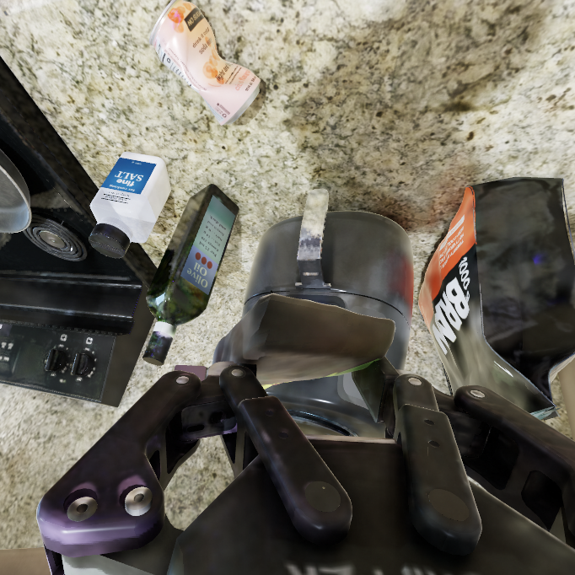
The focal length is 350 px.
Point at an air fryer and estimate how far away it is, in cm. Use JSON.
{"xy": [307, 244], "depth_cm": 45.1}
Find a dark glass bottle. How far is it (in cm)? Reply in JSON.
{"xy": [185, 272], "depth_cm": 49.6}
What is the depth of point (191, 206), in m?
0.584
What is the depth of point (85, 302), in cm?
85.0
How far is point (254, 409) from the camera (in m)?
0.094
